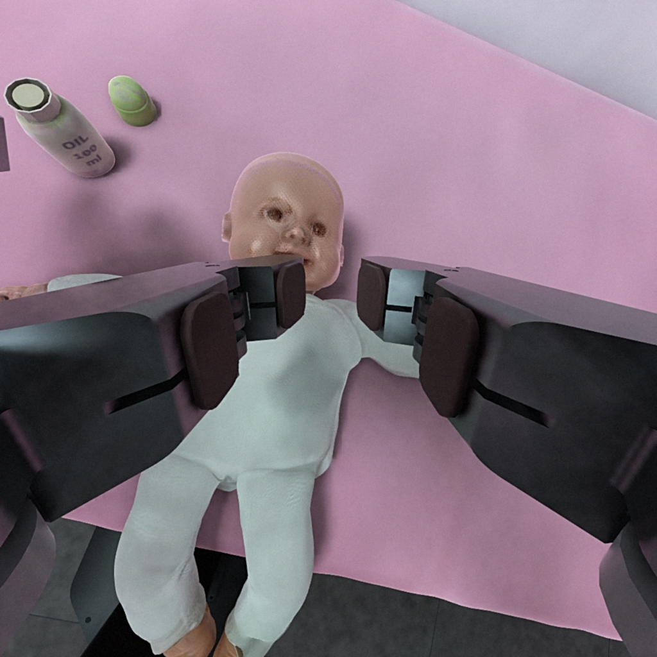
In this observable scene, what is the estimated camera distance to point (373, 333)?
273mm

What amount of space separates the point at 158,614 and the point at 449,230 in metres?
0.50

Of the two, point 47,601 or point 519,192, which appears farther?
point 47,601

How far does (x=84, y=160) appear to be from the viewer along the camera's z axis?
274 mm

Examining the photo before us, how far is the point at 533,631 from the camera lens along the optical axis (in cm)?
103.5

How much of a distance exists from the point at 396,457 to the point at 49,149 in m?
0.50

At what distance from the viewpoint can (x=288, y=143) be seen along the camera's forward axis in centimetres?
34.3

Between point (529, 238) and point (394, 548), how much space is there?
1.491ft

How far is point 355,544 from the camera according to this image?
28.0 centimetres

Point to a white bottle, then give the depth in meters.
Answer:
[84,158], 0.272 meters

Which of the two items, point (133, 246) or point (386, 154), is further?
point (386, 154)

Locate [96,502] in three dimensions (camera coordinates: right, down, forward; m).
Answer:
(-0.230, 0.173, 0.251)

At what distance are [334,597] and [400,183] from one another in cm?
135.2

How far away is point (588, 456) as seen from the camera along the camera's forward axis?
0.140 feet

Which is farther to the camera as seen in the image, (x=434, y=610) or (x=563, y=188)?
(x=434, y=610)

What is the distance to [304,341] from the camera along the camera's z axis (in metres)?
0.23

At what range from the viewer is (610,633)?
1.010 ft

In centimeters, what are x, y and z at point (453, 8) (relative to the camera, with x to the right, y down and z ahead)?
(20.1, -51.7, 40.8)
